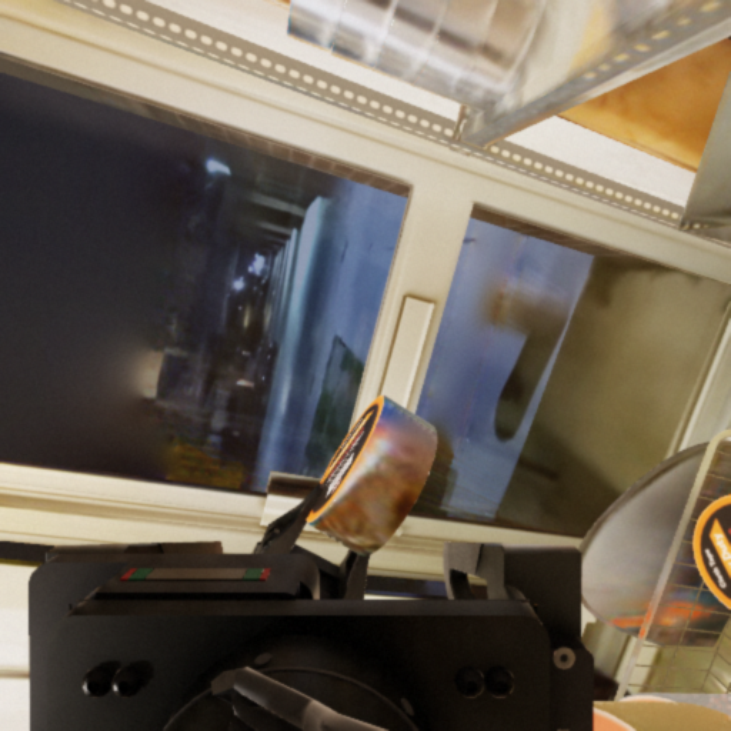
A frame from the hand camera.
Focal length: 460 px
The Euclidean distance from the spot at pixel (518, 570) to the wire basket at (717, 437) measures 59.7 cm.
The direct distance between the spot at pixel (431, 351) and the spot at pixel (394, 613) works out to 97.7 cm.
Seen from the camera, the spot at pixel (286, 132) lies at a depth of 89.0 cm.
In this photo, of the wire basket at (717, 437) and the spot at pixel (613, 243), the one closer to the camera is the wire basket at (717, 437).
